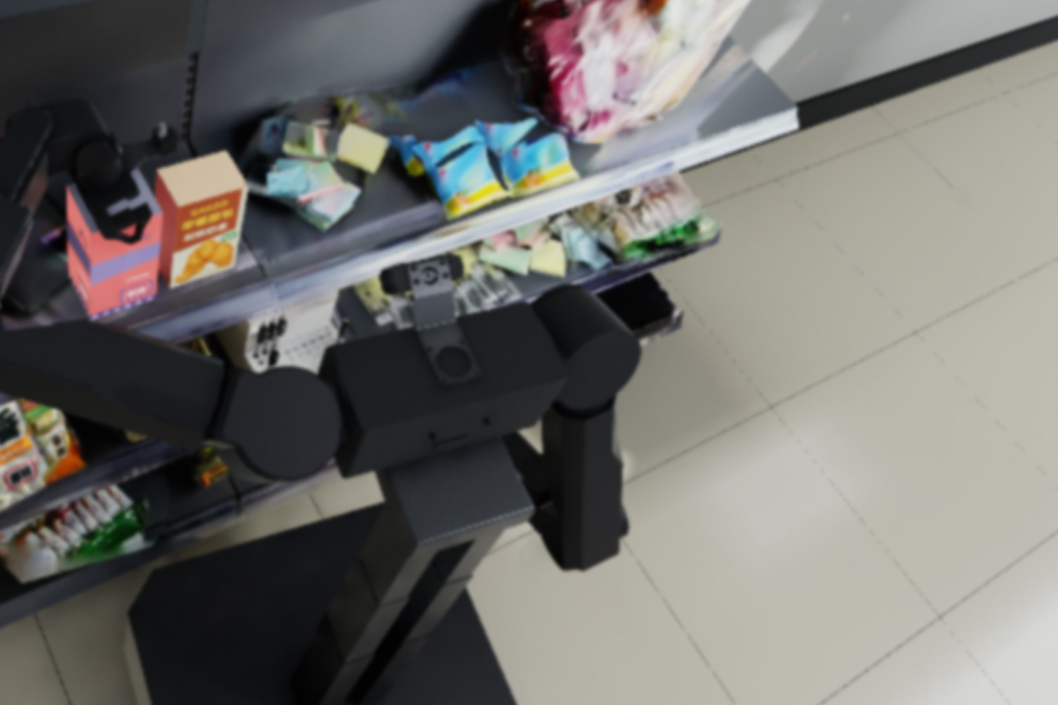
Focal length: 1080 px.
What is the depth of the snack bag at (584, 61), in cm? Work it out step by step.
Actual size ~ 28.6 cm
Endpoints: (510, 77), (657, 46)
Apparent size = sqrt((657 - 510)**2 + (77 - 46)**2) = 150 px
Depth = focal length * actual size / apparent size = 1080 * 28.6 / 150 = 205.9 cm
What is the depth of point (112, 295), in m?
1.505
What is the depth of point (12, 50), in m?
1.437
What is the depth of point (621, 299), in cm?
262.9
